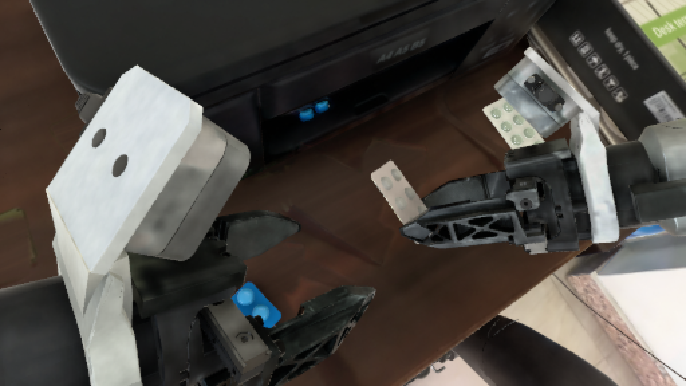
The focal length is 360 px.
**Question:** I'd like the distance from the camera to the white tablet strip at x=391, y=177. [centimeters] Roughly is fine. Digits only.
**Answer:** 27

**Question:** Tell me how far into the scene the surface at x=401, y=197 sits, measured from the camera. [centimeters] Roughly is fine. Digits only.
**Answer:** 26

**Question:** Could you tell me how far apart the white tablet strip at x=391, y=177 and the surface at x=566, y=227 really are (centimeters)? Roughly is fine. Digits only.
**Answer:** 12

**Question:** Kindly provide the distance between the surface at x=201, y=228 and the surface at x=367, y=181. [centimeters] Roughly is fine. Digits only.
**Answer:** 26

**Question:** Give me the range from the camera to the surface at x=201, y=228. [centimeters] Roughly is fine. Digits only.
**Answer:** 10

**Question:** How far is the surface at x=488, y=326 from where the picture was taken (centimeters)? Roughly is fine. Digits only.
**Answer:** 54

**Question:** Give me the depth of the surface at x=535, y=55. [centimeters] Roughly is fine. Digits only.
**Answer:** 18

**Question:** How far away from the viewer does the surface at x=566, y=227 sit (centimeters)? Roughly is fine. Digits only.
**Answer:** 20

